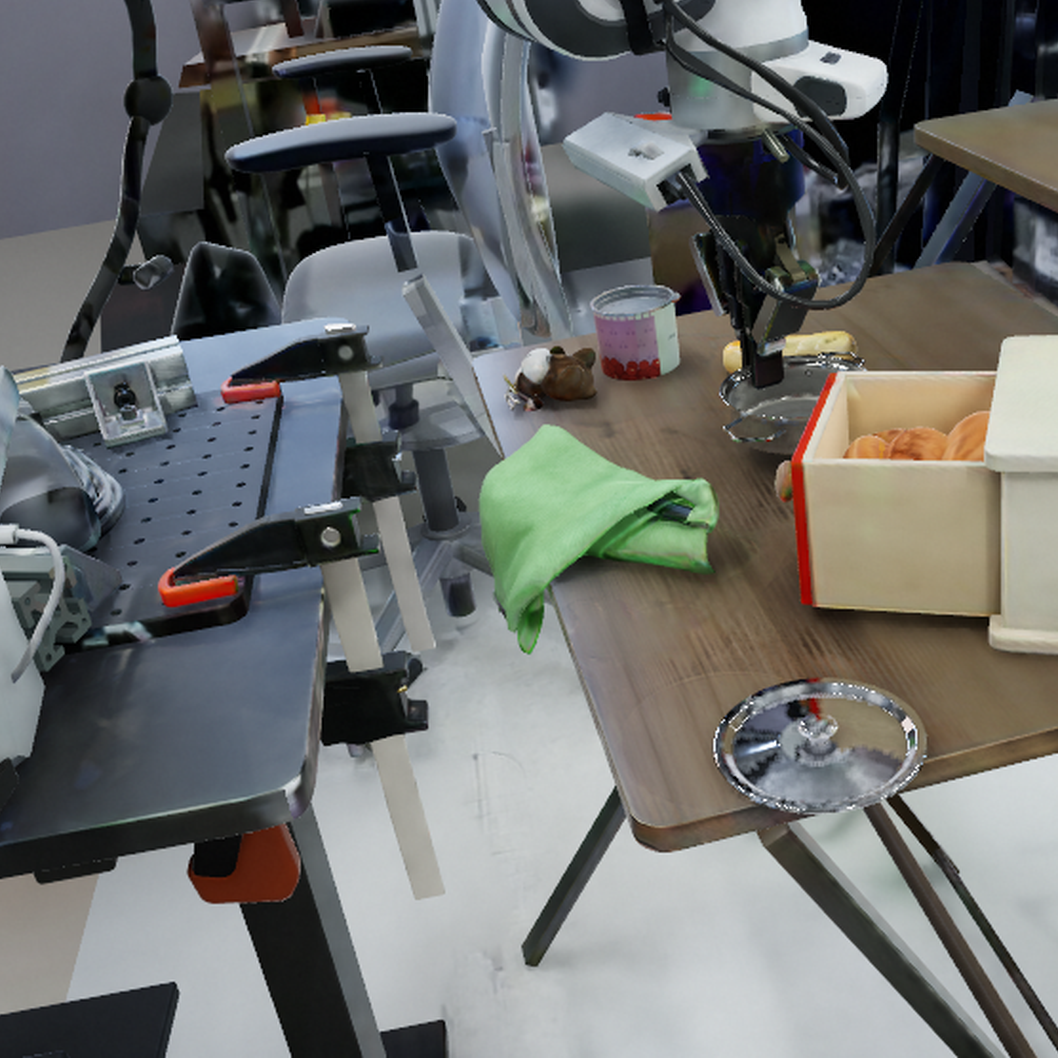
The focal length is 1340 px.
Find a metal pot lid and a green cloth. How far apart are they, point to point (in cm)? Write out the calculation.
Metal pot lid: at (828, 754), depth ~ 61.2 cm
Green cloth: at (531, 531), depth ~ 82.1 cm
Offset in the image plane ~ 17.8 cm
Depth offset = 82.1 - 61.2 = 20.9 cm
Total distance = sqrt(offset in the image plane**2 + depth offset**2) = sqrt(17.8**2 + 20.9**2) = 27.5 cm
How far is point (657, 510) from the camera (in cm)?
78.8
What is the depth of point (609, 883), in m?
1.559
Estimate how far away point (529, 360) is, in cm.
101.1
